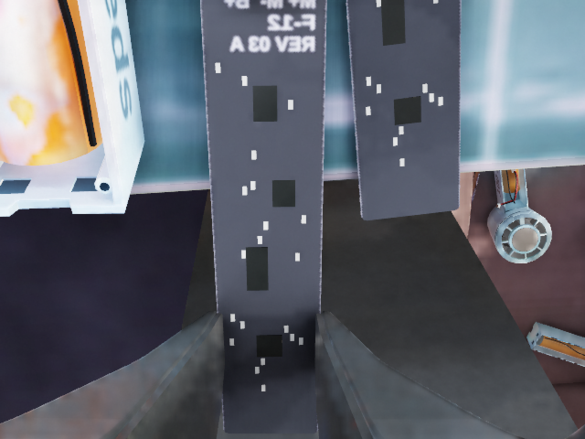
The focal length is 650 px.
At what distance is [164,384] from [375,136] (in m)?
0.066

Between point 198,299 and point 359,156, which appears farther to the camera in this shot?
point 198,299

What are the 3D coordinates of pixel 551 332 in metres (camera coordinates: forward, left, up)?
(0.793, -0.317, -0.138)

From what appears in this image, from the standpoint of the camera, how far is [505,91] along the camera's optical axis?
0.401ft

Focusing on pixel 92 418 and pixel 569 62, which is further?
pixel 569 62

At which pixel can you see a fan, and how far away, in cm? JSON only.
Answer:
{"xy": [516, 233], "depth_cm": 67.9}

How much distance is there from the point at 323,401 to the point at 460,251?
0.234 metres

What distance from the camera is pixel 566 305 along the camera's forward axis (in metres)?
0.798

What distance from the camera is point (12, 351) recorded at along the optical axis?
1095mm

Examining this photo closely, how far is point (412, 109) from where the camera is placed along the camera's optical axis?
12.0 centimetres

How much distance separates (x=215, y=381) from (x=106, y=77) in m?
0.054

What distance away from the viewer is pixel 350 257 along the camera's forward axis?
32.3 centimetres

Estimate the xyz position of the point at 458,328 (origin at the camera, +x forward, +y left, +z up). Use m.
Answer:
(0.267, -0.068, -0.045)

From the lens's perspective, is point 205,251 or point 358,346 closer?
point 358,346

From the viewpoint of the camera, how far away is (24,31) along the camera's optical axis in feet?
0.287

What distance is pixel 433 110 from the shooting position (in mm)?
121

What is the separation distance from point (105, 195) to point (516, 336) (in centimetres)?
20.5

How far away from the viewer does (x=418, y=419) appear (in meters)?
0.063

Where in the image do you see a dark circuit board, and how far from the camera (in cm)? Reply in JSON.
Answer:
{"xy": [396, 156], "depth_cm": 12.5}
